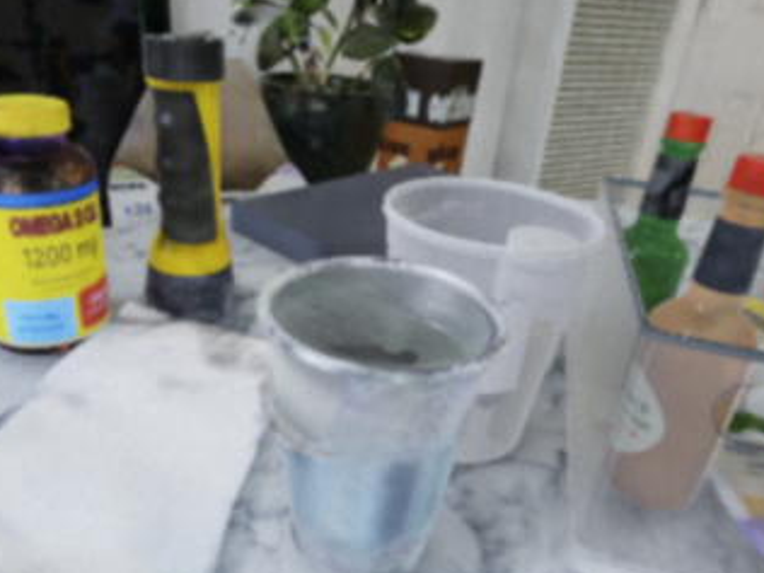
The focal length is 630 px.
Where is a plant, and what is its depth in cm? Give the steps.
Pixel: (310, 112)
Opposite edges: (256, 55), (430, 5)
Size in the image = √((430 − 256)² + (55 − 5)²) = 181 px
Real size ≈ 25.0 cm
Depth = focal length × real size / size in the image = 630 × 25.0 / 181 = 87.0 cm
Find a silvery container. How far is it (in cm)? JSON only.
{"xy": [390, 421], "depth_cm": 22.6}
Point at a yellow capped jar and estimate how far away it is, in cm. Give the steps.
Pixel: (22, 197)
Opposite edges: (22, 137), (44, 354)
Size in the image = √((44 − 22)² + (354 − 137)²) = 218 px
Real size ≈ 14.0 cm
Depth = focal length × real size / size in the image = 630 × 14.0 / 218 = 40.5 cm
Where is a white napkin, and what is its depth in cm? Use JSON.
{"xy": [153, 412], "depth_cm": 37.6}
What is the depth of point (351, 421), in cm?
22.9
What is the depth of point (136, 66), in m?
0.861
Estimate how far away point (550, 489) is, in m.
0.345
